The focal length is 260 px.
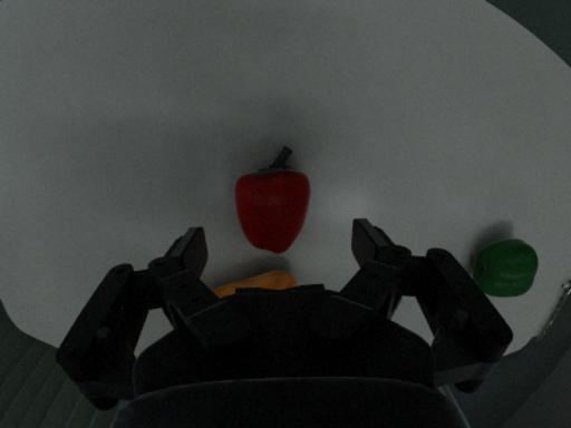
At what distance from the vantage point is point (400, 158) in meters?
0.243

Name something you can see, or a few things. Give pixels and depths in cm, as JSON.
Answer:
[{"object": "red bell pepper", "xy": [278, 205], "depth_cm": 18.9}, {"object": "green bell pepper", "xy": [518, 271], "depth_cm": 22.2}]

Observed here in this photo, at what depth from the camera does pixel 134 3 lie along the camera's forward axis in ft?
0.567

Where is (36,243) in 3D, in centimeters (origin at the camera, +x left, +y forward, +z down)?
(34.8, 25.1, 4.1)

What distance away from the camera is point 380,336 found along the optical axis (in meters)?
0.064

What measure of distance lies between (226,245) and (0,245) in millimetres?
406

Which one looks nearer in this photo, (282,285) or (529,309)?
(282,285)

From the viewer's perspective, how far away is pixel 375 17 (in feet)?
0.635

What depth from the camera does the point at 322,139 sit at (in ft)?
0.767

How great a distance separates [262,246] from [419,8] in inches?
11.21

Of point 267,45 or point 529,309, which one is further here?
point 529,309

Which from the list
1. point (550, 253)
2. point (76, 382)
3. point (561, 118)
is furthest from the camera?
point (550, 253)

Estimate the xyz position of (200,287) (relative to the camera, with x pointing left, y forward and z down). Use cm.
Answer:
(2.7, 7.9, 2.3)

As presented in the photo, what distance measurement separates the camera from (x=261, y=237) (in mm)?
203

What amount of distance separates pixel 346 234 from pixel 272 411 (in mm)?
253

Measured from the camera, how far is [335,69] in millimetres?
212

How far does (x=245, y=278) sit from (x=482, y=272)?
293 mm

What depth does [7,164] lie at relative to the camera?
0.691 feet
